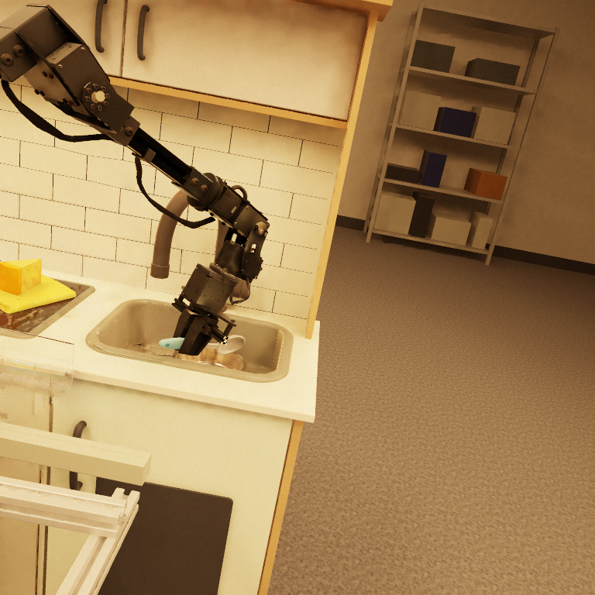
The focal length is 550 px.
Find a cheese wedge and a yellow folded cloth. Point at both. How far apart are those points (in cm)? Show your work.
Cheese wedge: at (21, 274), depth ≈ 70.1 cm
Yellow folded cloth: at (58, 294), depth ≈ 73.9 cm
Gap across the image ≈ 3.9 cm
Depth gap = 73.9 - 70.1 = 3.8 cm
Straight-line distance = sqrt(gap across the image^2 + depth gap^2) = sqrt(3.9^2 + 3.8^2) = 5.4 cm
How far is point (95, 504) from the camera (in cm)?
41.3
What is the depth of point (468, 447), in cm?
181.7
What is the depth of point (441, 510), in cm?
148.6
